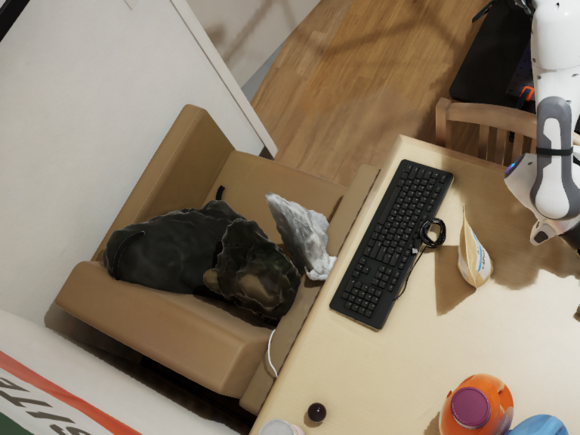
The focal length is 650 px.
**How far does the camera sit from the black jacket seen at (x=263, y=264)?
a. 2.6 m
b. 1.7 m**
b

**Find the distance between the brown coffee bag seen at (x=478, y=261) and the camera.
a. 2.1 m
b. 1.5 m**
b

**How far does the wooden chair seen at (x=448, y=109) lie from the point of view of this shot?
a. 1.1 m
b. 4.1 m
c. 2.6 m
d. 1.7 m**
d

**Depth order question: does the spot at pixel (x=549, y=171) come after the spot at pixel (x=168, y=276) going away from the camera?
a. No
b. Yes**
a

